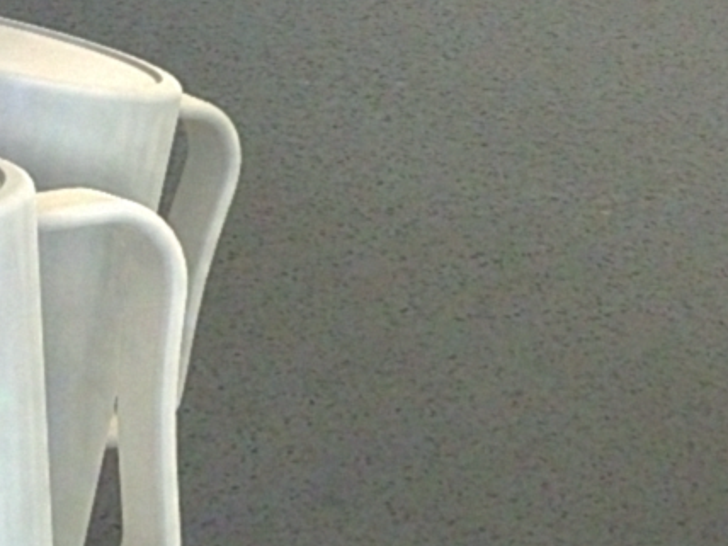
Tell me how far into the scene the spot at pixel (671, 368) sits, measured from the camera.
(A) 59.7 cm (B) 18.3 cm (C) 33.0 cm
A
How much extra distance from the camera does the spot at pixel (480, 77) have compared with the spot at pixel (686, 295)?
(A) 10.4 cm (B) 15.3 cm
B
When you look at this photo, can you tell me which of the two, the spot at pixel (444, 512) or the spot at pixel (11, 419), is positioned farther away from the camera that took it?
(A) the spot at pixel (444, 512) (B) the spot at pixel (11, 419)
A
